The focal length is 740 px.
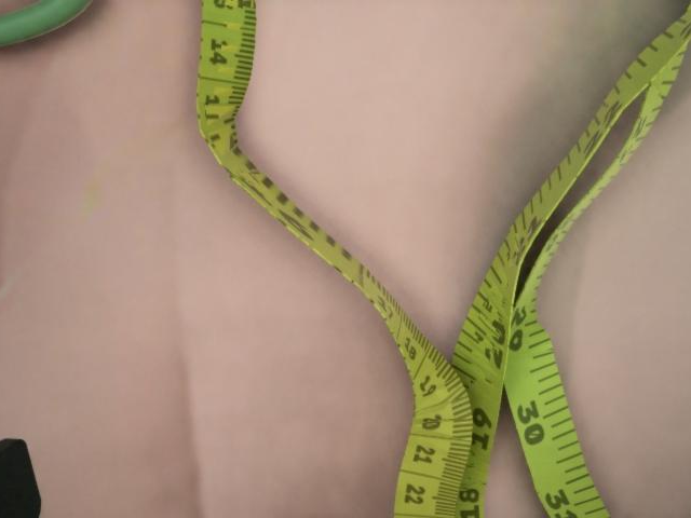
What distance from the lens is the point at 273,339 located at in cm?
17.0

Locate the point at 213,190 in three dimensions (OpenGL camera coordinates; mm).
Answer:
(-28, 15, -157)

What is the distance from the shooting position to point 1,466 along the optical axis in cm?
10.2

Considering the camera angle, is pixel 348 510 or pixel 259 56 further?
pixel 348 510

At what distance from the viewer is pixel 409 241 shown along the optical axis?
16.3 cm

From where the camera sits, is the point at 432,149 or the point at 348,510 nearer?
the point at 432,149

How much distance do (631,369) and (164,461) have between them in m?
0.12

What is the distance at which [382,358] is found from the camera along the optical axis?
6.82 inches

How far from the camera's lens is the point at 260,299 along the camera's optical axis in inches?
6.56

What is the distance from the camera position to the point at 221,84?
0.469 feet

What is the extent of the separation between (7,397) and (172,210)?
61 mm

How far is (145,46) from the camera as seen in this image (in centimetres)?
14.6

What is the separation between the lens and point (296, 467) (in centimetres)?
18.4

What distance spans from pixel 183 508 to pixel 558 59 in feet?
0.46

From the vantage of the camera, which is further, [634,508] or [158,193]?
[634,508]

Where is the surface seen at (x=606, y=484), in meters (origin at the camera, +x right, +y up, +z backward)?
(0.068, -0.058, -0.189)

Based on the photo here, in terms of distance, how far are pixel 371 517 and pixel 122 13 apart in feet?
0.44

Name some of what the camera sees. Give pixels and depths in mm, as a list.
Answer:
- yellow measuring tape (442,440): 166 mm
